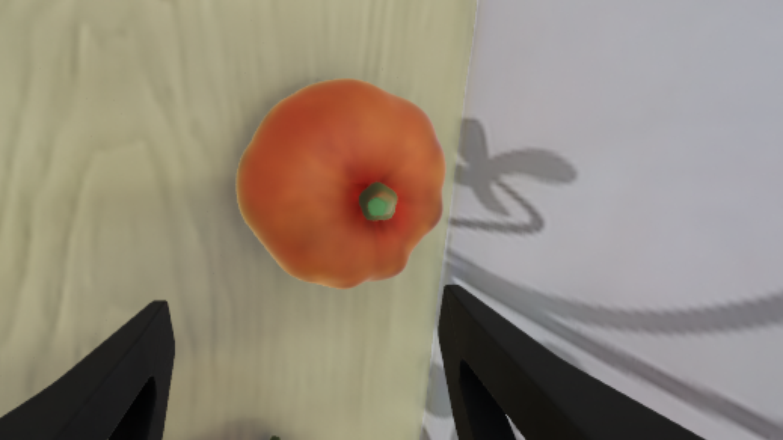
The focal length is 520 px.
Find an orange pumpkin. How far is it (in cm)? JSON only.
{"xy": [332, 208], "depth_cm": 17.9}
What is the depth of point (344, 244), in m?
0.183
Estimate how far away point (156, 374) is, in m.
0.099
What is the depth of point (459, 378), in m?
0.097
